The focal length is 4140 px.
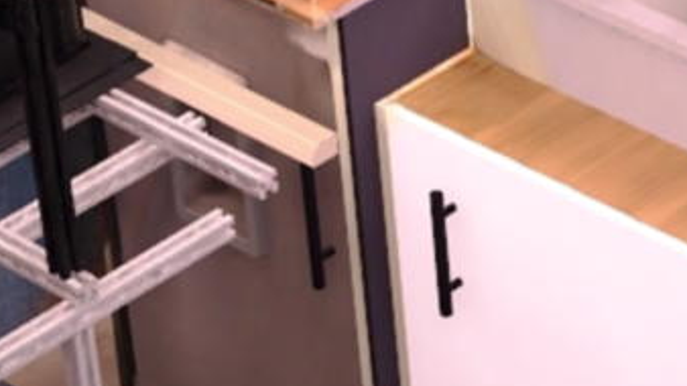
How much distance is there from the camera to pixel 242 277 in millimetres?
3850

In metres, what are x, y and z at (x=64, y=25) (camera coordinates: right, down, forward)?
(-0.234, -0.141, 3.480)

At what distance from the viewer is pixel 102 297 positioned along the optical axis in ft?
10.68

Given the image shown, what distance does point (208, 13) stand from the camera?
145.41 inches

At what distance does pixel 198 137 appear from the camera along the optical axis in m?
3.40

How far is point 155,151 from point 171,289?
0.54m

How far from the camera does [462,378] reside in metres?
3.73

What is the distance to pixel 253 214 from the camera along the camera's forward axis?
3.77 metres

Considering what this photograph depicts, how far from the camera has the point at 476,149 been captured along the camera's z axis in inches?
140.43

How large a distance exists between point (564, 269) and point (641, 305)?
3.53 inches

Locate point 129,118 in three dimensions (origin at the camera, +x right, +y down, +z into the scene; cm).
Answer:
(-17.8, -6.1, 344.0)

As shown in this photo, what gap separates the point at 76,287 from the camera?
323.4 cm

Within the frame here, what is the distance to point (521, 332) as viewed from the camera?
3.63 metres

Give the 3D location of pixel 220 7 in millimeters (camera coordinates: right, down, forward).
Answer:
(-109, -165, 3675)
